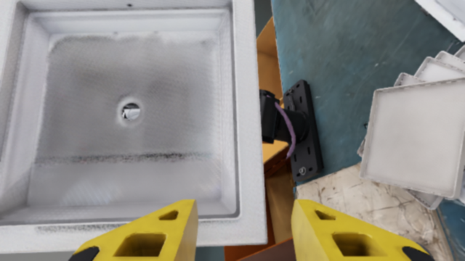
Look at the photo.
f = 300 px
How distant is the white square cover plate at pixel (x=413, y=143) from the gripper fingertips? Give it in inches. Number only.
12.1

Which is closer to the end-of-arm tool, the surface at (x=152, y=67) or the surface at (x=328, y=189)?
surface at (x=152, y=67)

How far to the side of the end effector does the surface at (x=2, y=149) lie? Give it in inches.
left 4.9

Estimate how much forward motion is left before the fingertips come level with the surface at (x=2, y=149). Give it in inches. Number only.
2.0

